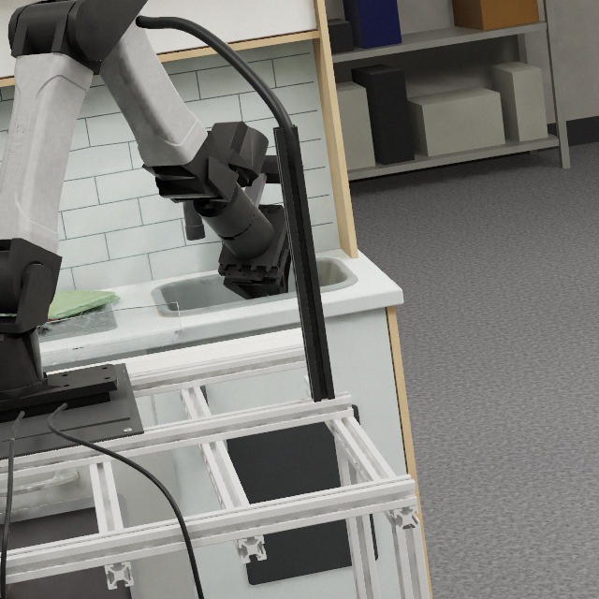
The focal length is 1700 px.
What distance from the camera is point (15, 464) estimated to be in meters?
1.544

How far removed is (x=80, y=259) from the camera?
2.191 meters

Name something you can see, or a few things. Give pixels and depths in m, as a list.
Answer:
- light green cloth (80, 298): 2.122 m

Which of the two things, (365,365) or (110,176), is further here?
(110,176)

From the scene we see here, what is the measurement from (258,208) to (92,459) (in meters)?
0.575

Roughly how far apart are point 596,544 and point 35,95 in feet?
4.840

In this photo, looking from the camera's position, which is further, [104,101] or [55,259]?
[104,101]

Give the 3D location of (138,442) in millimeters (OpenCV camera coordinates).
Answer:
(-148, 132, 1566)

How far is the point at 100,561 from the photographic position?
1.308m

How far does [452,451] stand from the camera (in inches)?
131.38

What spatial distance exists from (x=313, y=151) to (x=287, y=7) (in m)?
0.203

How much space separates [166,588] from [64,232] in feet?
1.579

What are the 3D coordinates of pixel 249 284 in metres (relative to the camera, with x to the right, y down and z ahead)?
(-0.060, -0.017, 2.023)

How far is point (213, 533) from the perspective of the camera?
4.345 ft

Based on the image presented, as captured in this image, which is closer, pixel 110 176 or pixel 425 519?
pixel 110 176

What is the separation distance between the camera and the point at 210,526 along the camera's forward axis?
51.85 inches

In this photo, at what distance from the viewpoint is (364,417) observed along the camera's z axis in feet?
6.608

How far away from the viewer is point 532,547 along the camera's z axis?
2.821 metres
